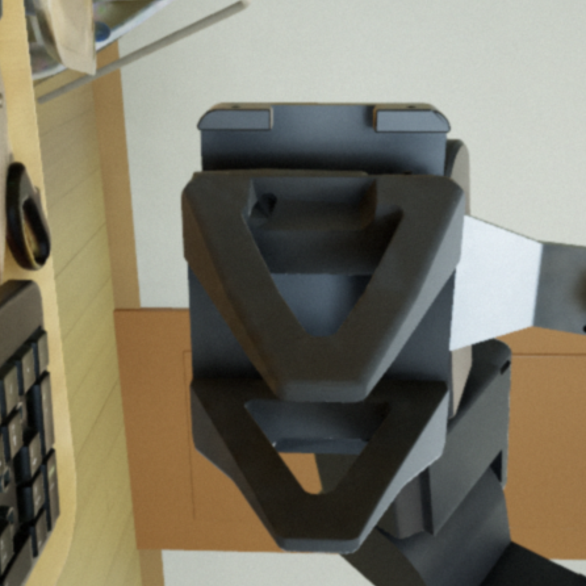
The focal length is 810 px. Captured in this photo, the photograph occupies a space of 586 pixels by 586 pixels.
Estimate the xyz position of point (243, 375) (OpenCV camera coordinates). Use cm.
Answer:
(-1.3, 2.2, 21.7)

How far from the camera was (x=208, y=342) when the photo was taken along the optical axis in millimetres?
214

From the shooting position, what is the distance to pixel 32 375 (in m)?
0.33

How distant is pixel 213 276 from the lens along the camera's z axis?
17.2 centimetres

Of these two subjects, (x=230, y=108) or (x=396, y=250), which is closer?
(x=396, y=250)

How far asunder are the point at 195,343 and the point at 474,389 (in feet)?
0.84

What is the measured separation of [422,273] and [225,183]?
54mm

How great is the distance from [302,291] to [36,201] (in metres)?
0.18

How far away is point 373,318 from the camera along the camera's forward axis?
153mm

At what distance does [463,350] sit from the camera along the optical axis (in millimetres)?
410

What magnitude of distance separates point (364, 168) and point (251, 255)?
61mm

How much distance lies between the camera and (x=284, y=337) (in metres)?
0.15

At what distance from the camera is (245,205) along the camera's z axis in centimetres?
18.5

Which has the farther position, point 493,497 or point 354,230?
point 493,497

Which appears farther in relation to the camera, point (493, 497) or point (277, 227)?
point (493, 497)

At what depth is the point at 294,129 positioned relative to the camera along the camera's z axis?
216mm

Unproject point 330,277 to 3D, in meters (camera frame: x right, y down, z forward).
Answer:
(0.011, -0.004, 0.230)
